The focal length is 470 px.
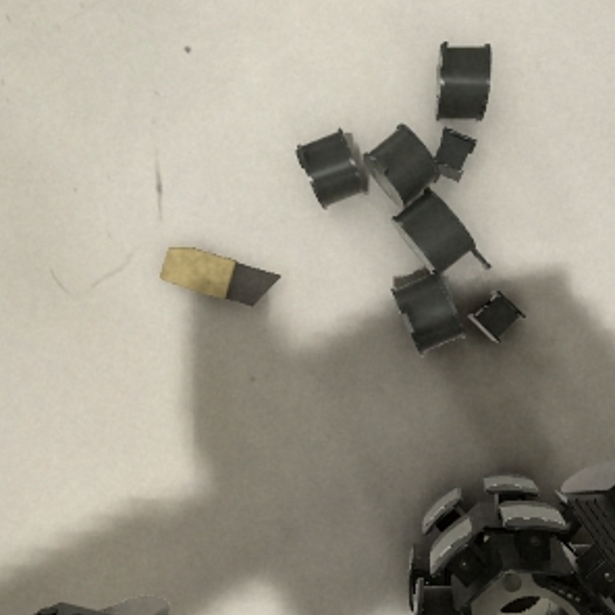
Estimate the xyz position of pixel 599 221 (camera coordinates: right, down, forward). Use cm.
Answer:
(13.4, -4.0, 19.9)

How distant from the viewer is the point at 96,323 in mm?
248

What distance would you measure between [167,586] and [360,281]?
0.559 feet

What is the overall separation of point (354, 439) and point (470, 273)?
9.4cm

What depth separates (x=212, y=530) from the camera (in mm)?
235

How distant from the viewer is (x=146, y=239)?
244 mm

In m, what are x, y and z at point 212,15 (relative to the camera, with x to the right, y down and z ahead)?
(-0.045, -0.146, 0.238)

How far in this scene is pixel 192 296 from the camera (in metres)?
0.239

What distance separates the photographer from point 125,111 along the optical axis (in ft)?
0.810

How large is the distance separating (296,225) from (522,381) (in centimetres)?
12.8

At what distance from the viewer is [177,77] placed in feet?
0.792

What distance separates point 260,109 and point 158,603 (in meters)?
0.202

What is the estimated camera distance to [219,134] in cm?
23.7

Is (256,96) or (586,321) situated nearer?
(586,321)

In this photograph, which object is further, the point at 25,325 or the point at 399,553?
the point at 25,325

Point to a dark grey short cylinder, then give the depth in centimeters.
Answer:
[466,82], 18.1 centimeters

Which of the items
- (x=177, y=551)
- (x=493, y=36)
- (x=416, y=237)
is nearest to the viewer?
(x=416, y=237)

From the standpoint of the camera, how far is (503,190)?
20.8cm

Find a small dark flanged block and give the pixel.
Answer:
[493,310]
